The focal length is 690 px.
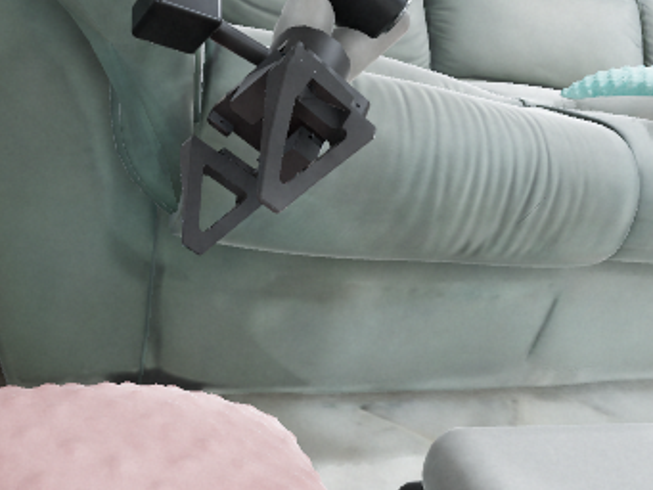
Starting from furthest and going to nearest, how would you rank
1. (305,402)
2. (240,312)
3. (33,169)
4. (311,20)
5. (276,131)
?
(305,402), (240,312), (33,169), (311,20), (276,131)

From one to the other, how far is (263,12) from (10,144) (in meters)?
0.56

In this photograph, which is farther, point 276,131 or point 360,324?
point 360,324

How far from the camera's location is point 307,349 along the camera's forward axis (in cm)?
89.4

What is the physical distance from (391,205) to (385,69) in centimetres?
30.9

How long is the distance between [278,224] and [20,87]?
0.27m

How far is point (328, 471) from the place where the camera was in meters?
0.86

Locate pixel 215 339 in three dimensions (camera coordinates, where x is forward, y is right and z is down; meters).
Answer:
(0.838, -0.134, 0.115)

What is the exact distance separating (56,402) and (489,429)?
1.535 feet

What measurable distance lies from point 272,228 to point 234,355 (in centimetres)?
22.5

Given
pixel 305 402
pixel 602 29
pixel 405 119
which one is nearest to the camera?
pixel 405 119

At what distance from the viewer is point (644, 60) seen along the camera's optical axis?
1.54 metres

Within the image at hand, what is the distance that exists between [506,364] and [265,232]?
497 mm

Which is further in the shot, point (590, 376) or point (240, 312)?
point (590, 376)

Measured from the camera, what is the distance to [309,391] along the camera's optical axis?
3.049ft

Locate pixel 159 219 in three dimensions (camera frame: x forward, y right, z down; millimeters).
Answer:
(747, -179, -28)

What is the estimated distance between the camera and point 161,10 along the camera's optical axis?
39.2 cm

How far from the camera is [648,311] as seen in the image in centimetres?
109.1

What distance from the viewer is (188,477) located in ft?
0.93

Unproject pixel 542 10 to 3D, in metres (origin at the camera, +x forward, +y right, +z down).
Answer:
(1.399, 0.436, -0.472)

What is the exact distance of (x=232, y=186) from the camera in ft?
1.54

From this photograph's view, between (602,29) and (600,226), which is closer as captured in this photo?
(600,226)

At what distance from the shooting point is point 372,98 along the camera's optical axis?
0.73 metres
